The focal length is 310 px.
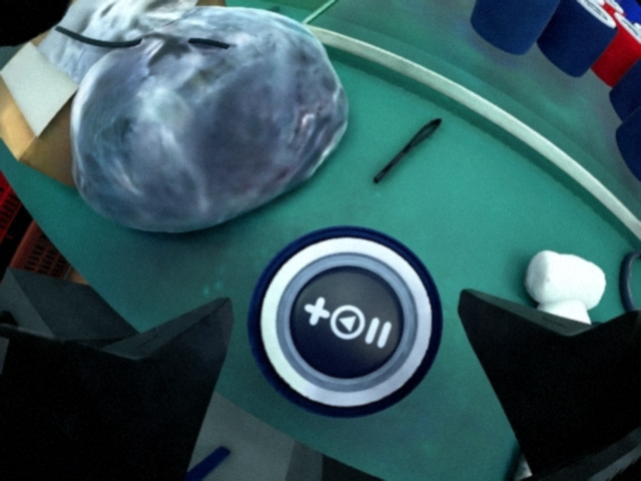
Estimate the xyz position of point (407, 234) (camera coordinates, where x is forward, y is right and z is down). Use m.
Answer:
(0.230, 0.067, -0.004)

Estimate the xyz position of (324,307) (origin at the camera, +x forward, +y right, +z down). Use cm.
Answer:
(12.3, 0.1, 2.7)

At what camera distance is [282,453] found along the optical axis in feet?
2.34

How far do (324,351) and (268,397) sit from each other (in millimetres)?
116

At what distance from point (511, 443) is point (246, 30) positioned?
1.208 ft

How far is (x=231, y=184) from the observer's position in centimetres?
19.1

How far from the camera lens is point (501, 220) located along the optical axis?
232 millimetres

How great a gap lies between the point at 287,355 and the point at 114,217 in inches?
6.95

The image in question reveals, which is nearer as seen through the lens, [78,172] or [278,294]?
[278,294]

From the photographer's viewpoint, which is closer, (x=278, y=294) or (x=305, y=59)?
(x=278, y=294)

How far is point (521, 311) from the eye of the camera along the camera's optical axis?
7.6cm

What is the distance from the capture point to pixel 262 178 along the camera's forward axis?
0.652 feet

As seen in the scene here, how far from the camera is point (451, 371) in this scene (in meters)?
0.20

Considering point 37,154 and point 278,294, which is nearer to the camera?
point 278,294

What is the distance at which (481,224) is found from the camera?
23.1 centimetres

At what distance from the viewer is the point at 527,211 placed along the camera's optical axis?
23.3cm

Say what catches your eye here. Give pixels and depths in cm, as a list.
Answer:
- blue bar (212, 464): 60.2 cm
- white mallet (586, 282): 17.4 cm
- ring (624, 284): 20.3 cm
- dark blue cylinder (382, 309): 12.2 cm

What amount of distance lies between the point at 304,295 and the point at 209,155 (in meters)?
0.10
